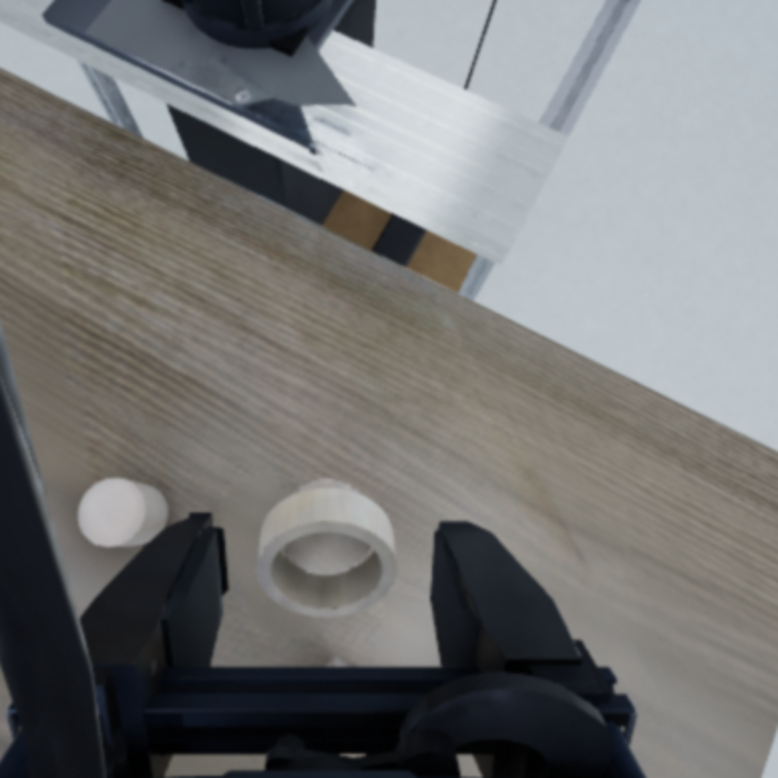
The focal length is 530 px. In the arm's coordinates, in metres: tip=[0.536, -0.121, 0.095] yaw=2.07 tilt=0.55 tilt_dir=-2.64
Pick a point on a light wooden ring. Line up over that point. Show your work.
Light wooden ring: pixel (304, 509)
Where the gripper would land: (330, 554)
Gap right in the picture ≈ -0.007 m
Gap up in the picture ≈ 0.013 m
Picture right, in the arm's axes = (cos(yaw), sin(yaw)) = (cos(2.07), sin(2.07)) = (-0.479, 0.878)
Picture up, in the arm's axes = (-sin(yaw), cos(yaw)) = (-0.878, -0.479)
Move = gap right * picture right + gap up * picture up = -0.007 * (-0.479, 0.878) + 0.013 * (-0.878, -0.479) = (-0.008, -0.012) m
New position = tip + move = (0.536, -0.121) + (-0.008, -0.012) = (0.528, -0.133) m
Distance to move = sqrt((-0.008)^2 + (-0.012)^2) = 0.014 m
Lined up before the move (within 0.02 m)? 0.014 < 0.02, so yes
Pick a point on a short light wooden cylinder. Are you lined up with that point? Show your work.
Short light wooden cylinder: pixel (133, 503)
Where the gripper would land: (330, 554)
Gap right in the picture ≈ -0.085 m
Gap up in the picture ≈ 0.018 m
Picture right, in the arm's axes = (cos(yaw), sin(yaw)) = (cos(2.07), sin(2.07)) = (-0.479, 0.878)
Picture up, in the arm's axes = (-sin(yaw), cos(yaw)) = (-0.878, -0.479)
Move = gap right * picture right + gap up * picture up = -0.085 * (-0.479, 0.878) + 0.018 * (-0.878, -0.479) = (0.025, -0.083) m
New position = tip + move = (0.536, -0.121) + (0.025, -0.083) = (0.561, -0.204) m
Distance to move = sqrt(0.025^2 + (-0.083)^2) = 0.087 m
Lined up (within 0.02 m)? 0.087 >= 0.02, so no
